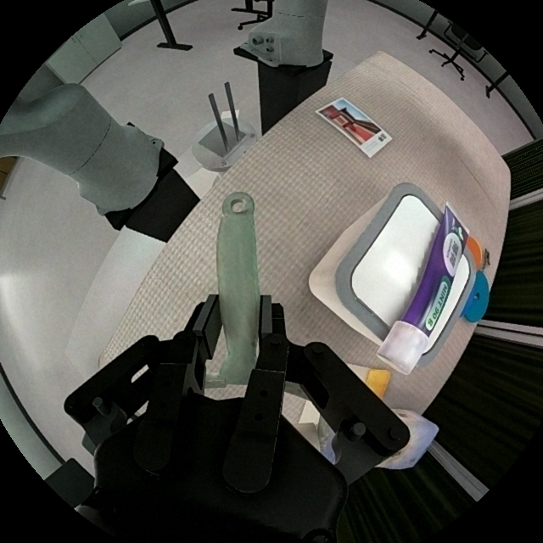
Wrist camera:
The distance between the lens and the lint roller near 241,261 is 12.5 cm.
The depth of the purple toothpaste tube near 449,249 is 14.1 cm.
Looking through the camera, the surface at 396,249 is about 15.7 cm away.
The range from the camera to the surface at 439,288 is 13.1 cm.
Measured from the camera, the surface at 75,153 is 15.3 cm away.
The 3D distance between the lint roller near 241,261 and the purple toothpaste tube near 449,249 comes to 17.5 cm.
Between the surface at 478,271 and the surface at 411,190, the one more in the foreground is the surface at 411,190.
